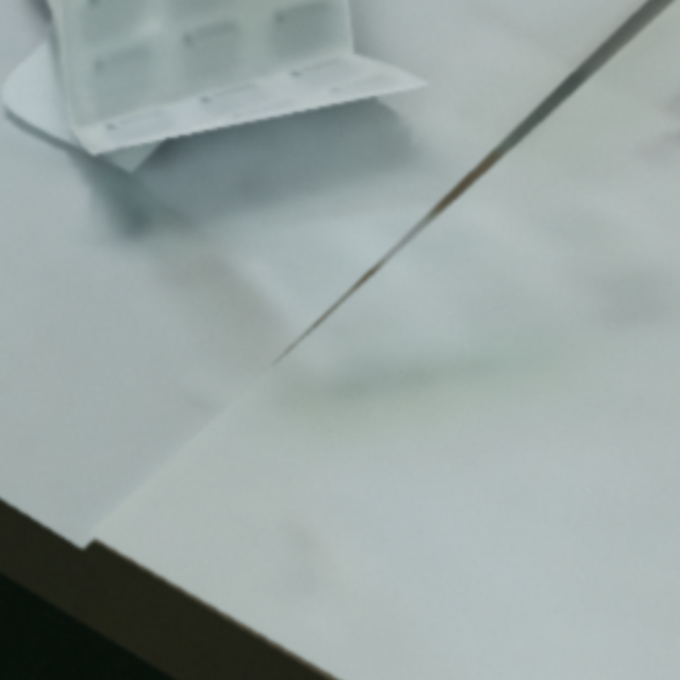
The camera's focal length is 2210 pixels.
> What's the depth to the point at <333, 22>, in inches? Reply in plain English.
Maybe 25.0 in.
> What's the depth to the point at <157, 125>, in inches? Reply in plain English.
Maybe 23.7 in.
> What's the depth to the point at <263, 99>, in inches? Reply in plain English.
Maybe 24.1 in.
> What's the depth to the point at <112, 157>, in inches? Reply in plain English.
Maybe 23.8 in.
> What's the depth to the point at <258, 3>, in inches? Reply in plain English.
Maybe 24.8 in.
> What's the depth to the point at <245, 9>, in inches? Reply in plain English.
Maybe 24.7 in.
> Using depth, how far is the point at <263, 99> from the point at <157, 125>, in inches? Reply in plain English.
The distance is about 1.2 in.
